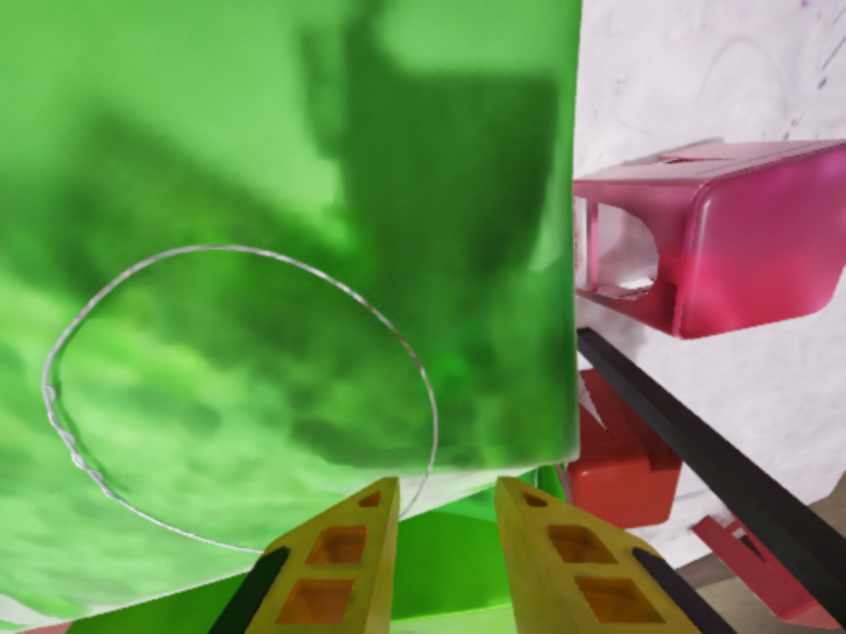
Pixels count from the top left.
distance from fingertips to the thin curved wire? I need it in cm.
Answer: That's about 14.6 centimeters.
Distance of the surface at x=263, y=223 from the gripper fingertips? I need it in cm.
Answer: roughly 9.8 centimeters
Compute the x-y correction (gripper frame, no approach) needed to point the gripper at the surface at x=27, y=572. I need it in cm.
Answer: That's 22.0 centimeters to the left and 10.0 centimeters down.
How far does the arm still need to advance before the fingertips are even with the surface at x=27, y=572? I need it in cm.
Answer: Roughly 2.2 centimeters.
wrist view, fingers at the surface at x=86, y=515, up or down?
Answer: Shift down, then it points at the surface at x=86, y=515.
Looking down from my wrist, is the surface at x=86, y=515 off to my left?
Answer: Yes
Along the direction of approach, how far does the surface at x=86, y=515 lie ahead of the tips? I need it in cm.
Answer: That'd be 2.4 centimeters.
